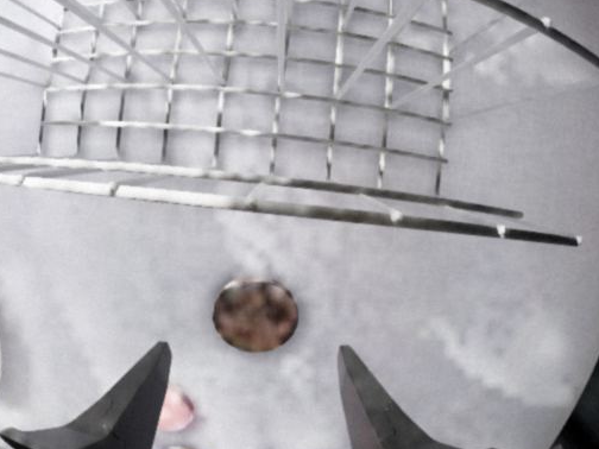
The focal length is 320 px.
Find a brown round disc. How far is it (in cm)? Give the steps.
Pixel: (250, 327)
Endpoints: (213, 314), (298, 314)
Span in pixels = 298 - 213 = 85 px
Real span ~ 4.6 cm
Distance from the camera = focal length * real span / span in pixels = 320 * 4.6 / 85 = 17.3 cm
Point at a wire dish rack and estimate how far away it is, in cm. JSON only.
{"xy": [401, 21], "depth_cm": 6.0}
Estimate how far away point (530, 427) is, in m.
0.19
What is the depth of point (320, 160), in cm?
15.8
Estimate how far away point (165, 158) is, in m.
0.16
